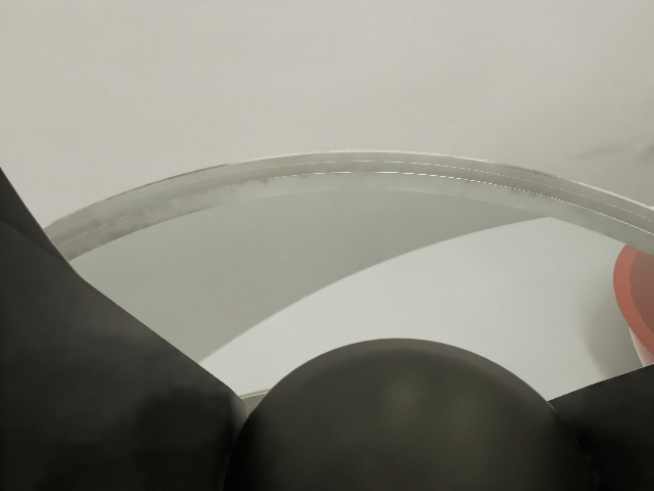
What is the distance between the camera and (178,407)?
65mm

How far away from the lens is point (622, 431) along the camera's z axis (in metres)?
0.079

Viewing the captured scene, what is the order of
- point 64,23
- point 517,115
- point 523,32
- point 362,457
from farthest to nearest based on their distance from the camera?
point 517,115 > point 523,32 > point 64,23 > point 362,457

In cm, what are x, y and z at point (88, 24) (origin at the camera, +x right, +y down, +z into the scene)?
(-19.4, -17.9, 59.1)

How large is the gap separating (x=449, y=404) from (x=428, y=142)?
0.624m

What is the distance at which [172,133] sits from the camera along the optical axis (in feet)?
2.159

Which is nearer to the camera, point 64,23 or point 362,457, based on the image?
point 362,457

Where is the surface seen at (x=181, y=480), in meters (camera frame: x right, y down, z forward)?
(-0.013, 0.021, 0.066)

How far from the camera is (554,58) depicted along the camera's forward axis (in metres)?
0.658

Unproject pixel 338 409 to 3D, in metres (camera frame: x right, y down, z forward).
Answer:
(0.001, 0.020, 0.088)

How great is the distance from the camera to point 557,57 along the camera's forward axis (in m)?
0.657

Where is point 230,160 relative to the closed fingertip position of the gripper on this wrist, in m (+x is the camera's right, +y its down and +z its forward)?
(-0.099, -0.108, 0.573)

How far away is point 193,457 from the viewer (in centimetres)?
7.1

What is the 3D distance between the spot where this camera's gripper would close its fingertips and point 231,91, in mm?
564

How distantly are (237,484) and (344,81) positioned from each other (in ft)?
1.933

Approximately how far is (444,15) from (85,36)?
0.300 metres

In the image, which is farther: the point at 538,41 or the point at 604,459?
the point at 538,41

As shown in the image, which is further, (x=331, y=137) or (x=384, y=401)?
(x=331, y=137)

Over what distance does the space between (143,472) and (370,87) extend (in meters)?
0.622

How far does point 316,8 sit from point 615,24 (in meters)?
0.267

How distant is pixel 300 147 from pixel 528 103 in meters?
0.217

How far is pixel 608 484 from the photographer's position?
8.3 cm

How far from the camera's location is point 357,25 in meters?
0.617

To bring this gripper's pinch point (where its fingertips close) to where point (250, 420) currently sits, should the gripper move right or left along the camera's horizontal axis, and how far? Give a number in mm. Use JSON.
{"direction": "left", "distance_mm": 18}

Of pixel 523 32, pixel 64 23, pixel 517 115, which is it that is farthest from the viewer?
pixel 517 115

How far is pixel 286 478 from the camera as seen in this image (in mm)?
82

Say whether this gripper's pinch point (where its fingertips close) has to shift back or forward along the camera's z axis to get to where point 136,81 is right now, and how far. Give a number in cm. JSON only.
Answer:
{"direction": "forward", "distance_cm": 51.6}
